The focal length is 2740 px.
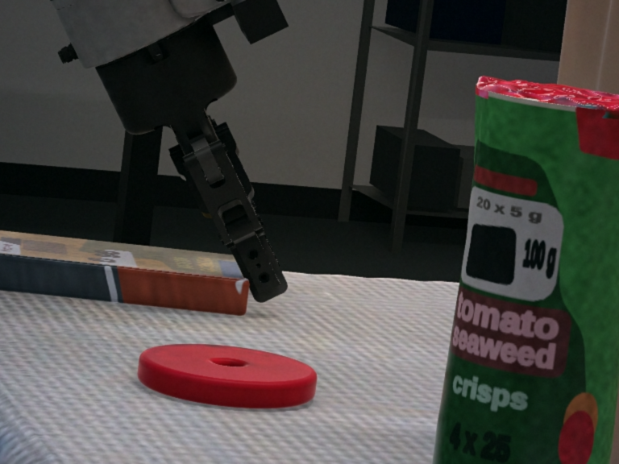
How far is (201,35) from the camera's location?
1632mm

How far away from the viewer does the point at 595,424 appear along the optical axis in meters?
1.02

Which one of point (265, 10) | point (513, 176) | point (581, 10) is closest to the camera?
point (513, 176)

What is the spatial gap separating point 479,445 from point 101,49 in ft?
2.15

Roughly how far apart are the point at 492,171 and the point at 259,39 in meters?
0.62

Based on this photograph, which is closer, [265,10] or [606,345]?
[606,345]

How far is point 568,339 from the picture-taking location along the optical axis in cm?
100.9

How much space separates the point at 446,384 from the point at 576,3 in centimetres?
35.8

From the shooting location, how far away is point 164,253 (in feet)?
5.58

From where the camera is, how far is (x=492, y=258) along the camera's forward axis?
3.325 ft

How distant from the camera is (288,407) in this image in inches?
54.99

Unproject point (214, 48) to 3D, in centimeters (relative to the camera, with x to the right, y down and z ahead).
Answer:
(-5.7, -11.0, 163.9)

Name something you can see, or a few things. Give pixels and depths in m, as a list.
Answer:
- green chips can (562, 235): 1.002 m

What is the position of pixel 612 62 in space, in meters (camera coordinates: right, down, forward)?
(0.141, -0.079, 1.281)

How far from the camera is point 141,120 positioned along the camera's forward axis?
163.3 centimetres

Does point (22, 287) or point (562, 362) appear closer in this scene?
point (562, 362)

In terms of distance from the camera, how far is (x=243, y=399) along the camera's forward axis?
54.38 inches

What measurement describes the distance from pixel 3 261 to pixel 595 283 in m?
0.68
